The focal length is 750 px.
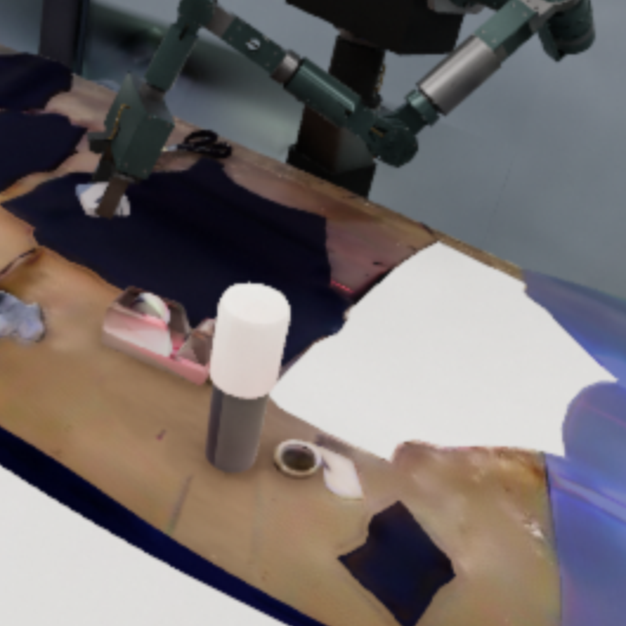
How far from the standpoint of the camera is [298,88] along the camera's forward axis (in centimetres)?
95.6

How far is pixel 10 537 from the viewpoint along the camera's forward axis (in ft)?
2.026

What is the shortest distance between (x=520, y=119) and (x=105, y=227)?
154.8cm

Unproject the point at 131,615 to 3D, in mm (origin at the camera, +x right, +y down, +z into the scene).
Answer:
(-156, 256, 586)

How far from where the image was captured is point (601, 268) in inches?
90.51

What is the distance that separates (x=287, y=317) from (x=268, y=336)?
26 mm

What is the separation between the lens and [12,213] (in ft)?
3.564

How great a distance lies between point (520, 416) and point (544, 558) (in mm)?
232

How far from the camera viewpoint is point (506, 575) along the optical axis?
28.85 inches

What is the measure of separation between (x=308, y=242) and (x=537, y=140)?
131.3cm

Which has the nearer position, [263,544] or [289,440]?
[263,544]

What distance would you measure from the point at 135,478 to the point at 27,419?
0.143 metres

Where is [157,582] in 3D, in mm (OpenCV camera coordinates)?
(-139, 237, 619)

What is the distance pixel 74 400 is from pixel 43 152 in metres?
0.628

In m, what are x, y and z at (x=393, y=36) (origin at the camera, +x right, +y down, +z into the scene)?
(0.134, -0.473, 1.212)

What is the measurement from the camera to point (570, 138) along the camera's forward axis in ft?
7.095

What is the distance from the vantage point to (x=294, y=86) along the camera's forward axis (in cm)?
95.4

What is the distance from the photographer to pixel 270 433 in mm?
842

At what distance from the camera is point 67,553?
0.620m
